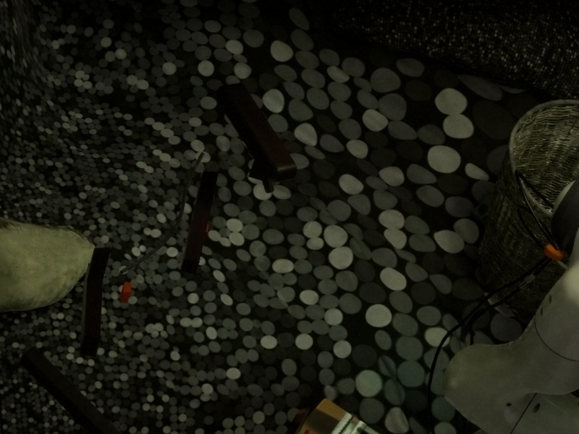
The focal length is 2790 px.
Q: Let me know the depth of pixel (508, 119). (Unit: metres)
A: 4.8 m.
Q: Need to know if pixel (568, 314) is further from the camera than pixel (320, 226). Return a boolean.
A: False
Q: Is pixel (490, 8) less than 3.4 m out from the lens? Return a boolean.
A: False
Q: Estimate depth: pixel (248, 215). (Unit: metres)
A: 4.6 m.
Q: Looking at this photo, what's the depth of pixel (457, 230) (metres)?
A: 4.7 m.
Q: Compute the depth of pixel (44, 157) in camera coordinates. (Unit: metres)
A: 4.5 m.
